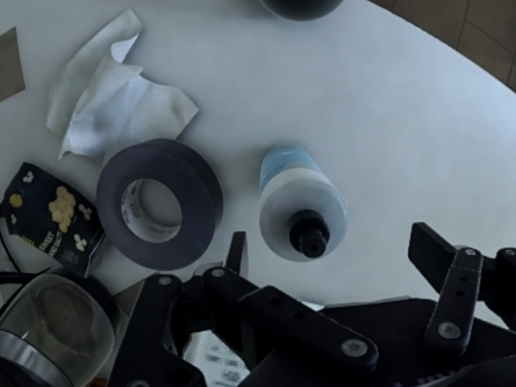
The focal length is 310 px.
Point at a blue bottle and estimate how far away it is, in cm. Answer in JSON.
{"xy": [282, 184], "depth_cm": 20.8}
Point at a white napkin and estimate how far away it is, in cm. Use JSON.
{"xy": [129, 113], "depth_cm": 34.8}
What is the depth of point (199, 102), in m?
0.36
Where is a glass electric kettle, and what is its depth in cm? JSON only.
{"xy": [56, 342], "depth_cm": 25.8}
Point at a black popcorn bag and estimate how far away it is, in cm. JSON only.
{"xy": [54, 226], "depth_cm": 31.7}
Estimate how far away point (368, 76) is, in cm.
36.6
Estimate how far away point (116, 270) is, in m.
0.39
